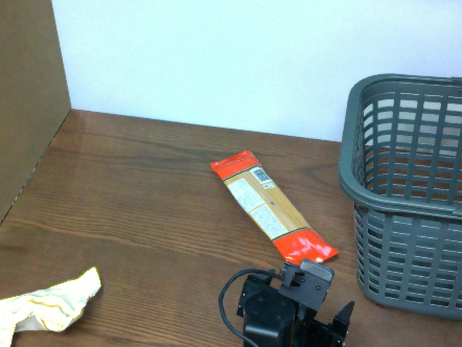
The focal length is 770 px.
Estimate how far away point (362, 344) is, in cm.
117.4
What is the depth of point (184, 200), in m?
1.442
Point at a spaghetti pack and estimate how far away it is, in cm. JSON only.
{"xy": [264, 190], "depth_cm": 140.1}
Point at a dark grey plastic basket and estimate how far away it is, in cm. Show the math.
Location: (414, 271)
Endpoints: (424, 76), (424, 315)
Size in pixels = 315 - 76 = 239 px
Actual size ≈ 36.8 cm
Depth = focal length * actual size / size in pixels = 770 * 36.8 / 239 = 118.6 cm
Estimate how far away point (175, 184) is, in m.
1.477
